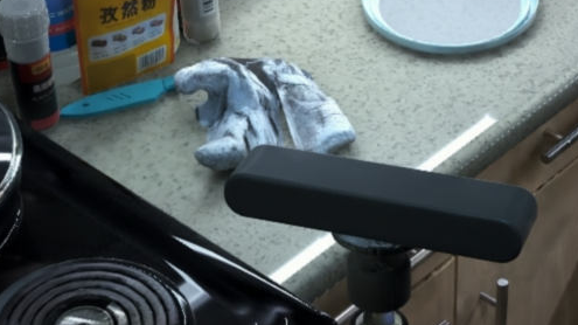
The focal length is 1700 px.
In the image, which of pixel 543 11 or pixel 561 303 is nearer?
pixel 543 11

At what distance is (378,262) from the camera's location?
38.59 inches

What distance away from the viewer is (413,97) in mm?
1705

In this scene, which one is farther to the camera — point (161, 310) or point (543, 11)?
point (543, 11)

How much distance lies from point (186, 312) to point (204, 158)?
224 mm

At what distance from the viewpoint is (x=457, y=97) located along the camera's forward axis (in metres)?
1.702

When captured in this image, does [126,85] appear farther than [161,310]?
Yes

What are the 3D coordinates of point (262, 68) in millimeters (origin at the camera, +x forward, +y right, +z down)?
(1683, -27, -93)

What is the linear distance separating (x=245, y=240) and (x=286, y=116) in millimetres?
166

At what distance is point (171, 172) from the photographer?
163.0 centimetres

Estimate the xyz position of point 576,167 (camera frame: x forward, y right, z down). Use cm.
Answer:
(188.3, 31.8, 0.6)

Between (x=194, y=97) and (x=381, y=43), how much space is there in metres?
0.210

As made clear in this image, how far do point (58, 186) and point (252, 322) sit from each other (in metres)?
0.254

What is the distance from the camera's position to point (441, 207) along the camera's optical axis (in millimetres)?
933

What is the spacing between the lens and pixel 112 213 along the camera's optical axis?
1.503m

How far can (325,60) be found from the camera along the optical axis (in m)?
1.760

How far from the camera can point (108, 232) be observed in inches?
58.70
